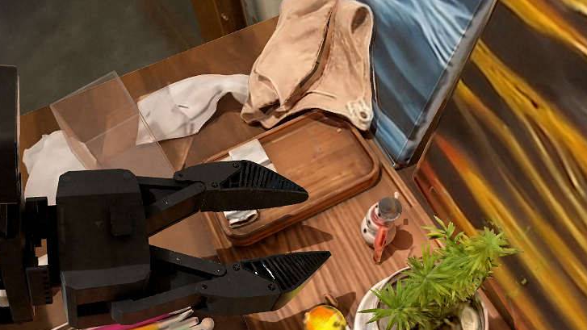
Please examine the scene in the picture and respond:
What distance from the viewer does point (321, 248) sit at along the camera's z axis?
1.455 ft

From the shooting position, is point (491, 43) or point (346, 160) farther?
point (346, 160)

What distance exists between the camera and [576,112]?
29.1 centimetres

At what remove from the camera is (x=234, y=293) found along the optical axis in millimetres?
302

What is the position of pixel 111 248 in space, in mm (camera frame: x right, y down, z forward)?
(-101, 47, 281)

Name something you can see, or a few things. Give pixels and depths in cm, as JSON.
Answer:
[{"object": "beige cloth", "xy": [337, 52], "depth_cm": 50.8}, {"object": "small snowman figurine", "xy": [378, 233], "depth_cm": 40.3}, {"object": "potted plant", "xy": [429, 311], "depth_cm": 35.1}]

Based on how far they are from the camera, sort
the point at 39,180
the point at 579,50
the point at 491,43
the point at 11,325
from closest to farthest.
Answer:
the point at 579,50
the point at 491,43
the point at 11,325
the point at 39,180

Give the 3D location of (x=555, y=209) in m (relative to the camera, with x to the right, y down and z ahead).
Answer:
(0.158, 0.027, 0.321)

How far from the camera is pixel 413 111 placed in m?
0.43

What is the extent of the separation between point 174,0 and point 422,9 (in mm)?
1605

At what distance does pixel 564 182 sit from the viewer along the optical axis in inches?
12.20

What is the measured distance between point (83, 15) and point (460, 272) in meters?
1.90

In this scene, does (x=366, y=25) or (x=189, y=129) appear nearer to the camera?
(x=366, y=25)

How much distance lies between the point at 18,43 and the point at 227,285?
6.129 ft

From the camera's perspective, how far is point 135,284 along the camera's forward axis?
275mm

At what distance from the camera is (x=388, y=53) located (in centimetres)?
45.0

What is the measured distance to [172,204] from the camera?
1.076 feet

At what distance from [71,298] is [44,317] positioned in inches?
8.37
